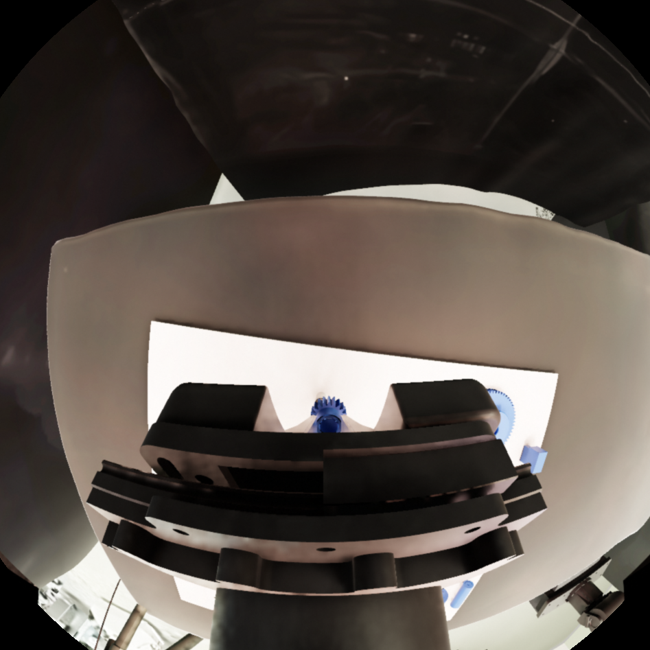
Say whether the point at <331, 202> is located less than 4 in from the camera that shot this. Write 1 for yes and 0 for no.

0

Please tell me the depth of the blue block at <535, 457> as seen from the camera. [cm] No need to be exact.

That's 18 cm.

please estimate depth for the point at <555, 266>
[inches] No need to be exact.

About 8 in.

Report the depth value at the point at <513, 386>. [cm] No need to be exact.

Approximately 20 cm.

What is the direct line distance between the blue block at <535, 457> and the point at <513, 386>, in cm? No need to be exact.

Somewhere around 7 cm.

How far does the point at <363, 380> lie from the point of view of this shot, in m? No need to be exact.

0.20 m or so.

